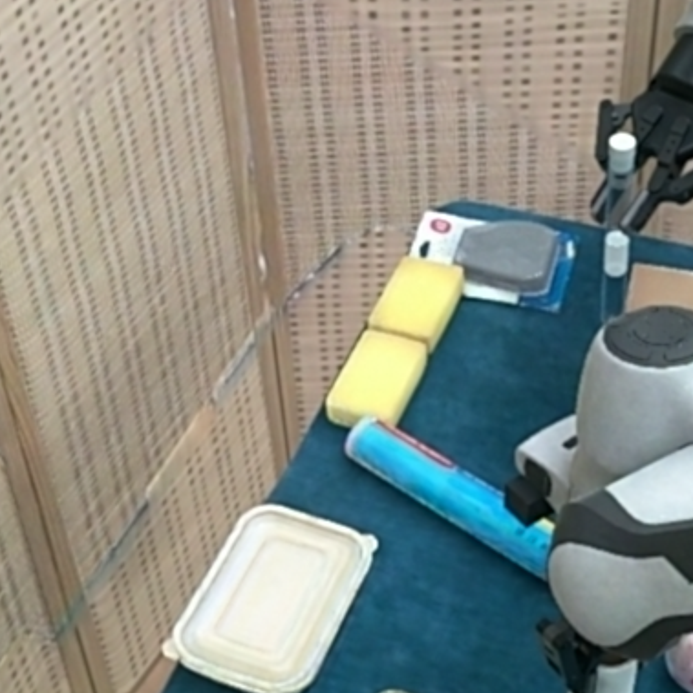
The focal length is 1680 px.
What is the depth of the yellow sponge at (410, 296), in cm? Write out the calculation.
True size: about 7.2 cm
Opposite edges: (387, 286), (451, 316)
Size in the image = sqrt((451 - 387)^2 + (316 - 286)^2) = 71 px
Distance = focal length * true size / size in the image = 1680 * 7.2 / 71 = 170.4 cm
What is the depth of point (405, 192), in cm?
216.7
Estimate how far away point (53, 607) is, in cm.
203.7
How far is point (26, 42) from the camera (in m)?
1.662
